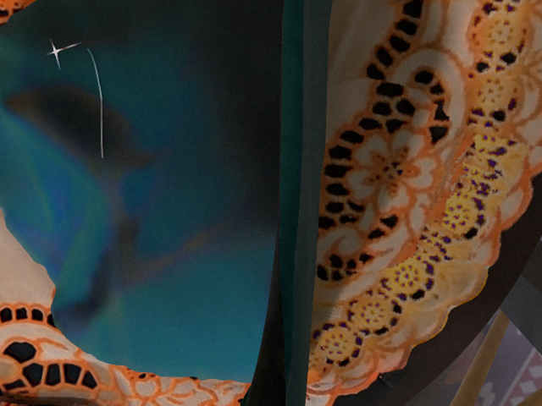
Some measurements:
What's farther from the viewpoint: the surface at (259, 388) or the surface at (268, 271)?
Answer: The surface at (268, 271).
What's farther from the viewpoint: the surface at (531, 335) or the surface at (107, 48)?
Answer: The surface at (531, 335).
What's farther from the viewpoint: the surface at (81, 305) or the surface at (207, 56)?
Answer: The surface at (81, 305).
